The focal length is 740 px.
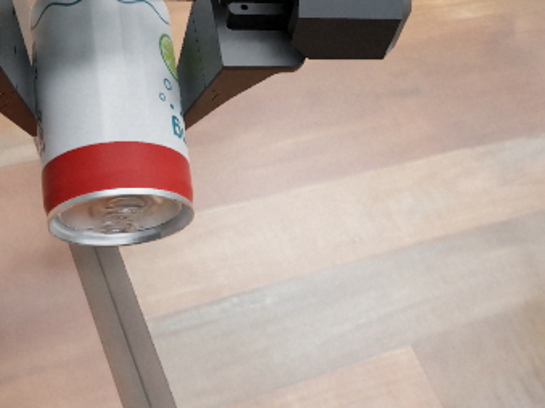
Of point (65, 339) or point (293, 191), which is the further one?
point (293, 191)

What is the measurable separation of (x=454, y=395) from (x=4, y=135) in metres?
0.261

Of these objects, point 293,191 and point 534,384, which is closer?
point 534,384

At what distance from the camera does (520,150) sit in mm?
454

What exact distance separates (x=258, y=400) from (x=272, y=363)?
20 millimetres

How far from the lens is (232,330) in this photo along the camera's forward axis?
0.348m

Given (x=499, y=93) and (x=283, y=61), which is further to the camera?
(x=499, y=93)

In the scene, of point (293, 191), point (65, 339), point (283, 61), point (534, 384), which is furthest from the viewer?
point (293, 191)

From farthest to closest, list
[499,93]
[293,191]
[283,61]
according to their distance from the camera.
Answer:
[499,93] → [293,191] → [283,61]

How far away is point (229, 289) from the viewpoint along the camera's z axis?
36.0 centimetres

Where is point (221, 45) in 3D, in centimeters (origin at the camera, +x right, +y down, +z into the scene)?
(-1.6, -5.0, 24.3)

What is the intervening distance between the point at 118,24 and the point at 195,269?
0.136 meters

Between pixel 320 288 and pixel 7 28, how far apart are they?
0.638 feet

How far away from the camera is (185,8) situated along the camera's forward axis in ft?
1.528

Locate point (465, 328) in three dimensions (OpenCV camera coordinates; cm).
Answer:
(9.8, 6.3, 37.3)

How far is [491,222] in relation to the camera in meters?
0.417

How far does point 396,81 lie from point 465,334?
172 mm

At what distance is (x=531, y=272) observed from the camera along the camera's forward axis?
0.402m

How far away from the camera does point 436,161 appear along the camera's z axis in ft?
1.427

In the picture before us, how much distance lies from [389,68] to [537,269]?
0.511 ft

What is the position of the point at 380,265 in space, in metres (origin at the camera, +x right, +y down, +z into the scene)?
(0.056, 0.032, 0.385)

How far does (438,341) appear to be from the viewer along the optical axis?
366 millimetres

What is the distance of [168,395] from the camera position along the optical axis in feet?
1.059
